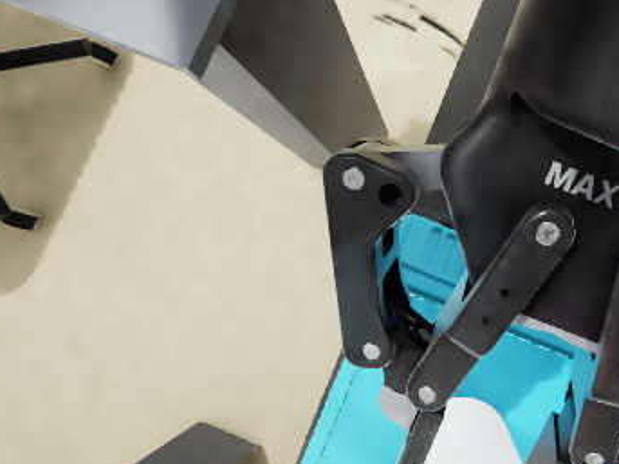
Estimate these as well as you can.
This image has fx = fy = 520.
Question: From where the camera stands, is pixel <455, 147> or pixel <343, 410> closer?
Answer: pixel <455, 147>

Question: What's nearer the camera in this picture, pixel <533, 331> or pixel <24, 60>?
Answer: pixel <533, 331>

Question: Give me the depth of pixel <181, 65>. I need it in centimetres. Just the number.
Answer: 22.2

Question: Give an estimate of the distance between pixel <455, 147> and pixel <533, 331>. I need it in centimetres. Just the number.
Answer: 11.0

